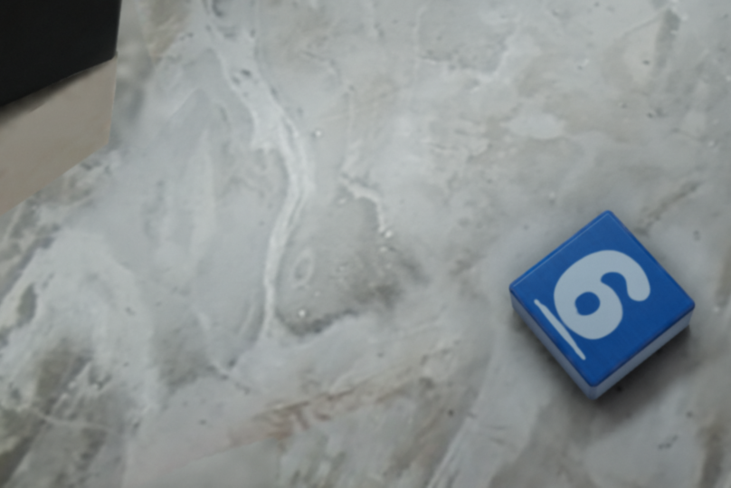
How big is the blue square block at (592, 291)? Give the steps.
Actual size ~ 2.9 cm
Endpoints: (556, 248), (647, 357)
Apparent size = sqrt((647 - 556)**2 + (357 - 248)**2) = 142 px
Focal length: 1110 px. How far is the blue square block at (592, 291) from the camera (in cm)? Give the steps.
Depth = focal length * actual size / apparent size = 1110 * 2.9 / 142 = 22.7 cm
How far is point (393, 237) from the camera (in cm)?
25.7
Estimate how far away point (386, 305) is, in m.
0.251
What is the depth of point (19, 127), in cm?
14.8
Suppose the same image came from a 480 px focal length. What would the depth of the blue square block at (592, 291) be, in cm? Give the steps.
Depth = focal length * actual size / apparent size = 480 * 2.9 / 142 = 9.8 cm
